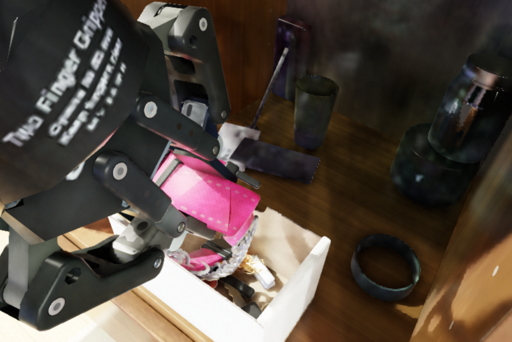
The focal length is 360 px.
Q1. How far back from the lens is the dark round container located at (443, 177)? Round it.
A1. ~40 cm

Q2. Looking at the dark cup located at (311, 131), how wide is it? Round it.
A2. ~5 cm

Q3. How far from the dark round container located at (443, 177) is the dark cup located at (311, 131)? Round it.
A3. ~17 cm

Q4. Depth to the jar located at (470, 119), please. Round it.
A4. ~37 cm

